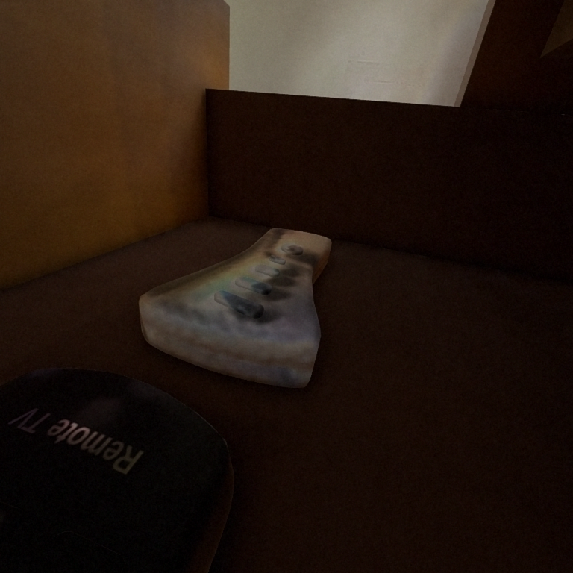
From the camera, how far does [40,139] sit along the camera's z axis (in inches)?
4.84

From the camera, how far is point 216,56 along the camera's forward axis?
0.227 metres

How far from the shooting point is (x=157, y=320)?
0.090 meters

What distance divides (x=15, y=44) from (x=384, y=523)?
0.203m

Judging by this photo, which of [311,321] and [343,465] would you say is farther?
[311,321]

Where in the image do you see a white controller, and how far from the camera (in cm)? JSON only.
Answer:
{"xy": [257, 321], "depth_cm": 8.5}

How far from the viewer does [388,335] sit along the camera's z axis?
121 millimetres

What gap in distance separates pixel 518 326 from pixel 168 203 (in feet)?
0.790

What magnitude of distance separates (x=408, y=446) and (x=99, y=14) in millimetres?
228

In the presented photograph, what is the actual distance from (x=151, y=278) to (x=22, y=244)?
5.6 cm

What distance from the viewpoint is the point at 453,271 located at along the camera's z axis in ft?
0.664

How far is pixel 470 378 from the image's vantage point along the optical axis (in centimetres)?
10.2

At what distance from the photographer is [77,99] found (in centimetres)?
13.4

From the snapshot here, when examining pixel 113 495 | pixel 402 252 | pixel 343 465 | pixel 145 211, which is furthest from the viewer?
pixel 402 252

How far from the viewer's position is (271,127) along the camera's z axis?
0.723ft

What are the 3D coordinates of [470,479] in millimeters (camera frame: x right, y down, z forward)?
(47, 49, 69)

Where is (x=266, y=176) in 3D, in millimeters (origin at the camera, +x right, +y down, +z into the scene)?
(-17, -97, 238)

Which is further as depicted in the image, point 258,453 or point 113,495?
point 258,453
